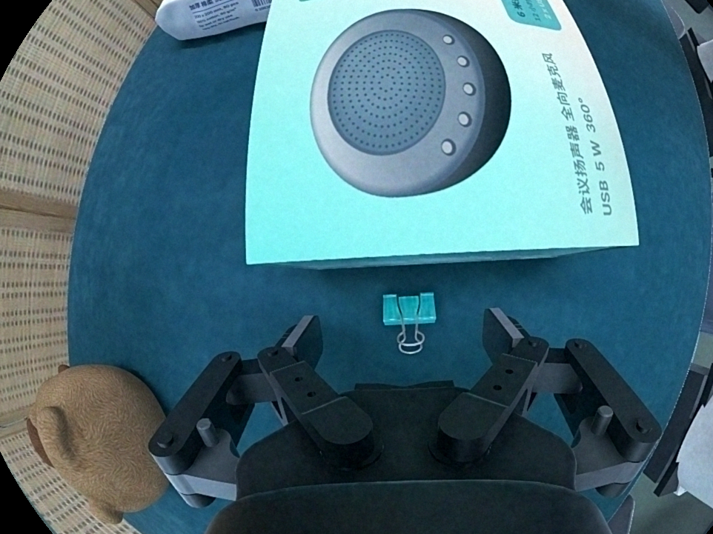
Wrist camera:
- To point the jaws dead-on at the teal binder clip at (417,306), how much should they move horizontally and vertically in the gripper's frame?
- 10 mm to the right, 1 mm up
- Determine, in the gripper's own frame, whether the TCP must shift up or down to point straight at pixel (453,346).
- Down
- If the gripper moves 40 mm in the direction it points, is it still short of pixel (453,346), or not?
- Nope
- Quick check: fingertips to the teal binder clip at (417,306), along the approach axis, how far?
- Around 24 mm
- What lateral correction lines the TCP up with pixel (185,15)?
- 201 mm to the left
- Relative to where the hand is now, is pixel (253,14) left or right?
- Left
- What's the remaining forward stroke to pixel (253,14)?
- Around 77 mm
